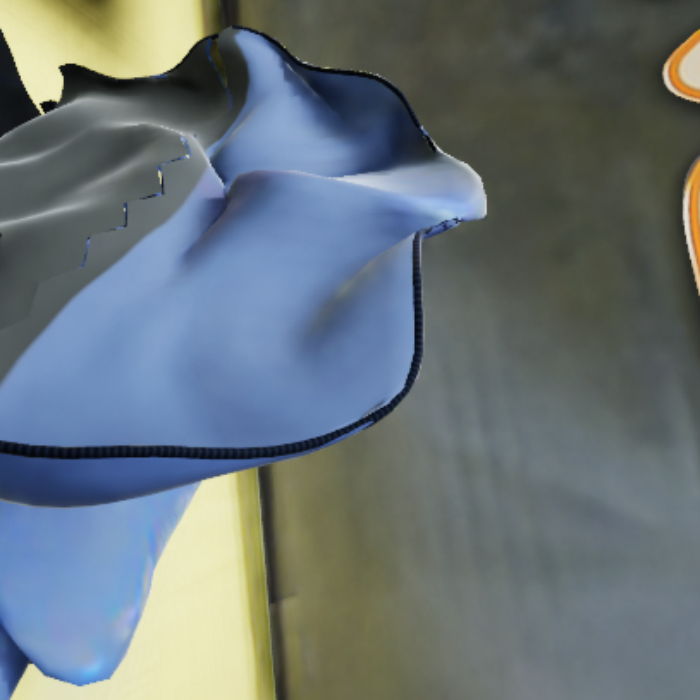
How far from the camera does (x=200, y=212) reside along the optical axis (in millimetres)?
247

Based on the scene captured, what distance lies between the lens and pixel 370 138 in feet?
0.912

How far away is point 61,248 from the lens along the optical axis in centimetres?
20.3

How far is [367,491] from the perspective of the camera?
55.1 cm

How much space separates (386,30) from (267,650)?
48.8cm

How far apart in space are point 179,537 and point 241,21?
0.449 metres

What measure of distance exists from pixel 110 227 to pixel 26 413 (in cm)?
7.4

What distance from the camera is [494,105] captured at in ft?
1.683

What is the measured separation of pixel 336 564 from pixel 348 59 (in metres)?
0.371

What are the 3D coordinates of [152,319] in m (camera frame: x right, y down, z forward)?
(-0.051, -0.008, 0.193)

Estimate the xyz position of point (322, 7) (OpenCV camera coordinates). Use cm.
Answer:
(-2.2, -26.9, 57.7)

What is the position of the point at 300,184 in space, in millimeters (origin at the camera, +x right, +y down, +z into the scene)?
(-15, -50, 225)

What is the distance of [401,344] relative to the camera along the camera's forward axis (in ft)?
0.540

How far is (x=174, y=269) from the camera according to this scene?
224 millimetres

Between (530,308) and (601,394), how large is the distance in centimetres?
6.8

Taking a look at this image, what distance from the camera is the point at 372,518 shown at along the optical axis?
1.802 feet

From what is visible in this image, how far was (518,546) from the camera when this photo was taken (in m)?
0.515

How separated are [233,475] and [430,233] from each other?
44.1 centimetres
